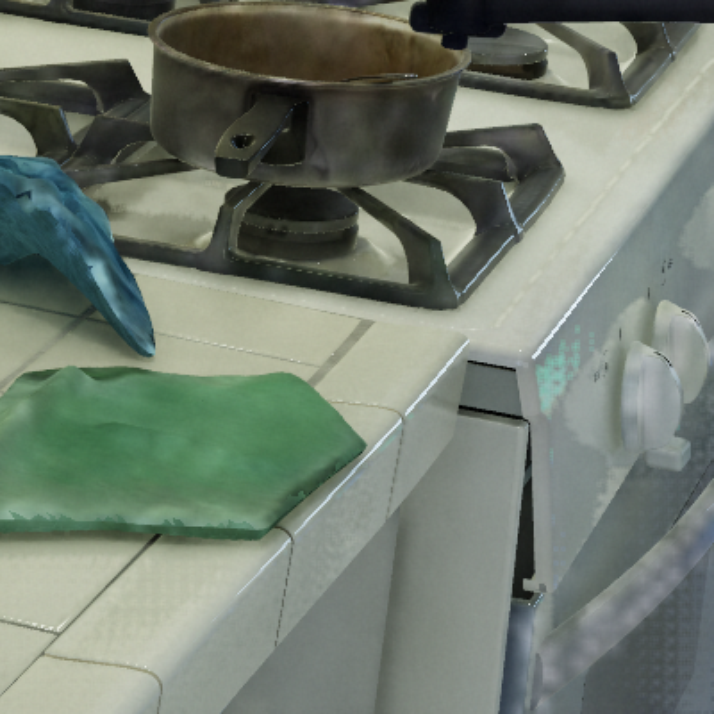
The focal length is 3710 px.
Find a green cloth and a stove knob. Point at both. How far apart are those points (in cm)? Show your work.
Green cloth: pixel (211, 463), depth ≈ 146.0 cm
Stove knob: pixel (661, 393), depth ≈ 184.0 cm
Difference in the image plane ≈ 23.1 cm
Depth difference = 184.0 - 146.0 = 38.0 cm
Total distance = √(difference in the image plane² + depth difference²) = √(23.1² + 38.0²) = 44.5 cm
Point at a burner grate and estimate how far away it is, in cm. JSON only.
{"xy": [657, 45], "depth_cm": 220.9}
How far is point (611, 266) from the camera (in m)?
1.829
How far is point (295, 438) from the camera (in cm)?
149.9
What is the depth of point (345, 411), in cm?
156.2
